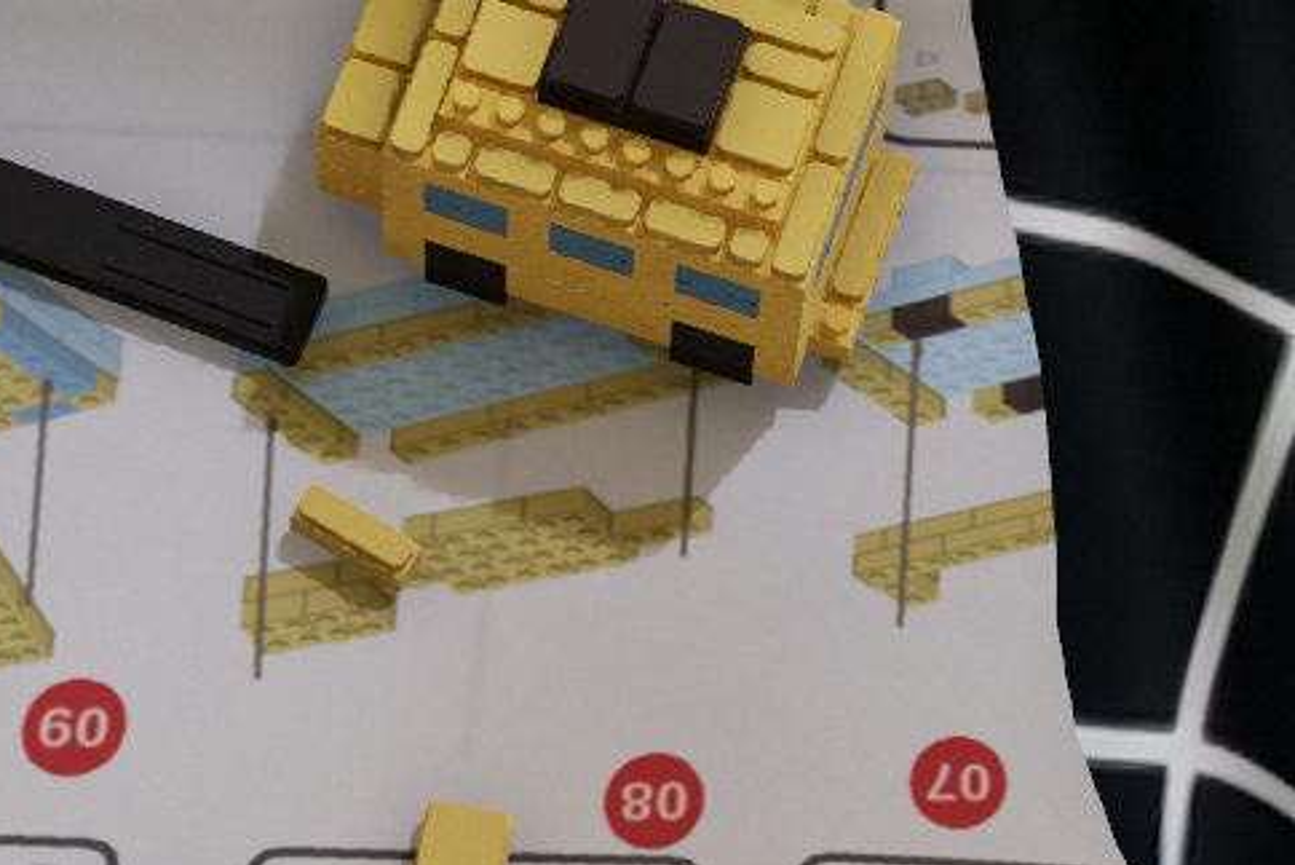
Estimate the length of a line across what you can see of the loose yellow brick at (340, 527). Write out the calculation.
True span ≈ 1.2 cm
Endpoints: (299, 503), (414, 571)
Apparent span = √((414 − 299)² + (571 − 503)²) = 134 px
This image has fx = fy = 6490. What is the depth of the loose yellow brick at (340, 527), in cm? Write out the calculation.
Distance from the camera = focal length × true span ÷ apparent span = 6490 × 1.2 ÷ 134 = 58.1 cm
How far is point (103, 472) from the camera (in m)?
0.582
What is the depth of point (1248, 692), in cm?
56.8
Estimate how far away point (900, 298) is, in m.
0.588
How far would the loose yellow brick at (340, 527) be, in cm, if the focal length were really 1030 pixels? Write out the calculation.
Distance from the camera = focal length × true span ÷ apparent span = 1030 × 1.2 ÷ 134 = 9.2 cm
